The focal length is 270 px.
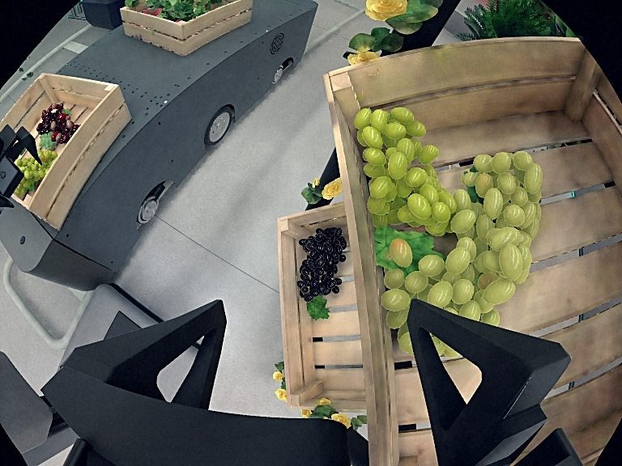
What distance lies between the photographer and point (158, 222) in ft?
3.280

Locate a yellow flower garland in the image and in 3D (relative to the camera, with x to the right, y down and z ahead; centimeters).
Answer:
(413, 10), at (9.0, -19.7, 16.5)

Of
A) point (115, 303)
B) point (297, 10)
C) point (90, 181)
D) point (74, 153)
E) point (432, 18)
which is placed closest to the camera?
point (432, 18)

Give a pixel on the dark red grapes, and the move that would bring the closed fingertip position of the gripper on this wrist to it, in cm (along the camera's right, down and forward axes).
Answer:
(45, 140), offset (-79.8, -31.5, 35.8)

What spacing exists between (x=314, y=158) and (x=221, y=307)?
1.242 m

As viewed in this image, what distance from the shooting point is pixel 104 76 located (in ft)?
2.119

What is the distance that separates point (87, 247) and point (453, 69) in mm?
950

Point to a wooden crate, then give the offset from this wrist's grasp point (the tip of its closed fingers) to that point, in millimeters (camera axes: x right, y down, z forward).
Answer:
(202,25), offset (-391, -782, 576)

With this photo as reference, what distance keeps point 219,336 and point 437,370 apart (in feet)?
0.317

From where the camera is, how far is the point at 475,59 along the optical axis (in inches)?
8.27

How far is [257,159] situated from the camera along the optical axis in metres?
1.208

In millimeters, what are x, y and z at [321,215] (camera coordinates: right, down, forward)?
(23, -40, 607)

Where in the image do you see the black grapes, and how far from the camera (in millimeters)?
[333,252], 618 millimeters

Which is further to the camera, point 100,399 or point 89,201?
point 89,201

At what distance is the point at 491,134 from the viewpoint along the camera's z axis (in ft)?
0.944

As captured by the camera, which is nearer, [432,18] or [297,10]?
[432,18]

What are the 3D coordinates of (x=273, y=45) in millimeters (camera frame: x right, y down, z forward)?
(-174, -869, 1016)

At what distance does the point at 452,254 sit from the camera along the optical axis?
200 millimetres

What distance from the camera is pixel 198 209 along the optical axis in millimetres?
1061

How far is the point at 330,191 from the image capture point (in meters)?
0.484

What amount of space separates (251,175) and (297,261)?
65.8 centimetres
